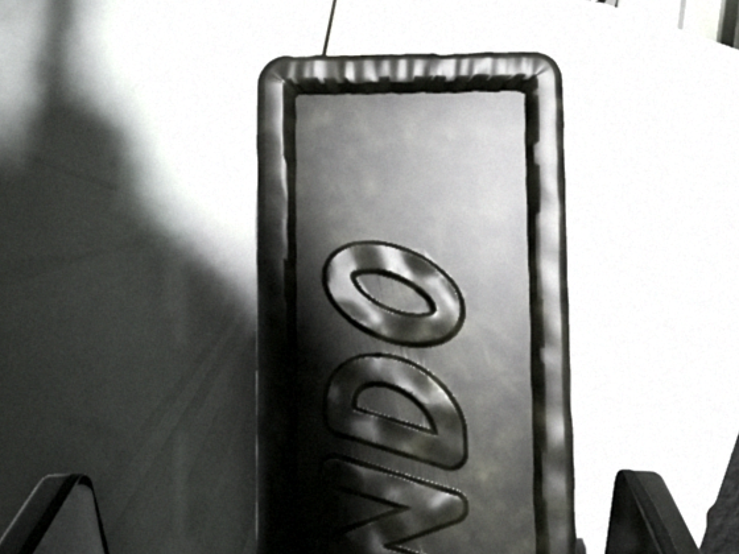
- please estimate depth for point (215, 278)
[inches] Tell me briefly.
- The camera depth at point (215, 278) is 6.9 inches.
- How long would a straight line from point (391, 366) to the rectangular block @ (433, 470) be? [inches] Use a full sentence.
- Measured in 3D, the distance from point (391, 366) to the rectangular block @ (433, 470) is 0.7 inches.
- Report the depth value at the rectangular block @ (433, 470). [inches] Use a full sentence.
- The rectangular block @ (433, 470) lies at roughly 5.5 inches from the camera.
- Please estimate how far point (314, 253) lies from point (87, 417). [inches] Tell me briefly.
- The distance separating point (314, 253) and point (87, 417) is roughly 2.3 inches.
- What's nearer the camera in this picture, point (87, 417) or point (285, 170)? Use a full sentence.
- Comparing how far point (87, 417) and point (285, 170) are from the camera, the nearer is point (285, 170).
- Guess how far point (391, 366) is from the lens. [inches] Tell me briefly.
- The distance between the lens and point (391, 366) is 5.6 inches.
